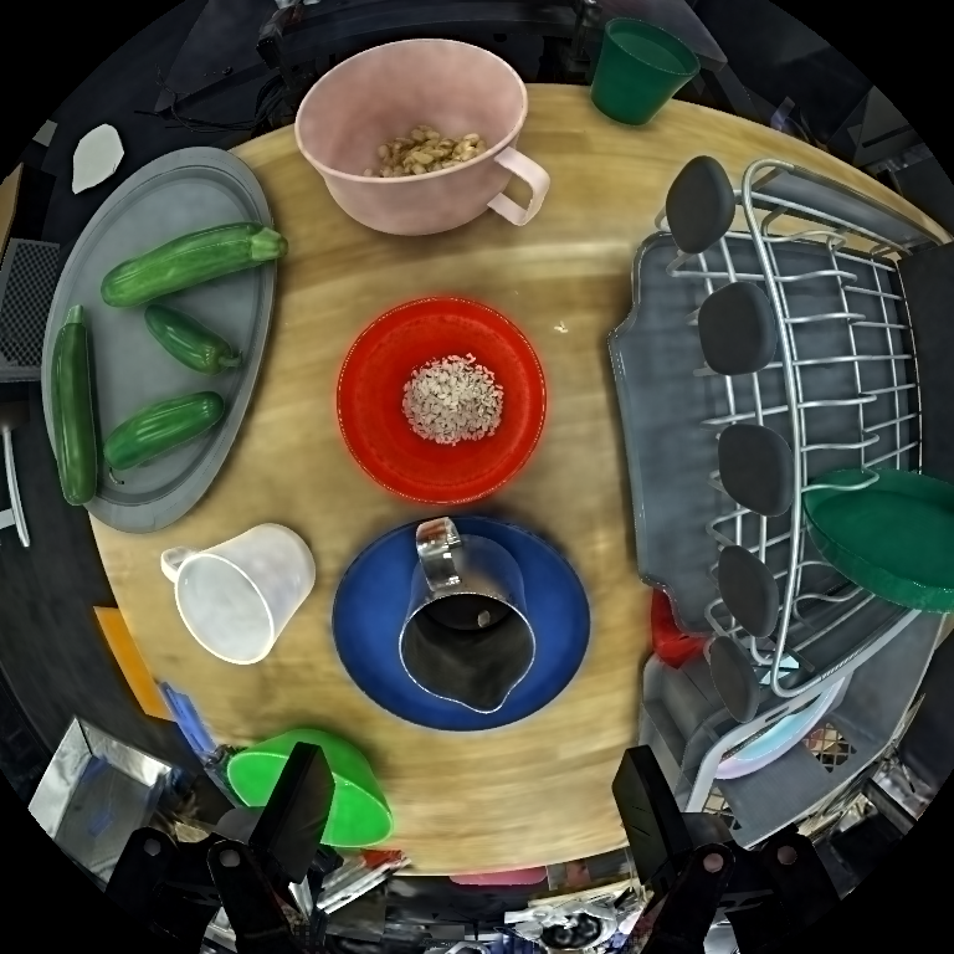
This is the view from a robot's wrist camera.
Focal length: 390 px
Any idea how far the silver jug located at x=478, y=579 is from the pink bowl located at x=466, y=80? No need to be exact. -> Roughly 0.31 m.
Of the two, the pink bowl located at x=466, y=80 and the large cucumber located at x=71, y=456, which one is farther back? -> The large cucumber.
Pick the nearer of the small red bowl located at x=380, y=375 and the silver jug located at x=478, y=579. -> The silver jug.
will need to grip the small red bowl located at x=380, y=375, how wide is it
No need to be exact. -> Roughly 0.11 m.
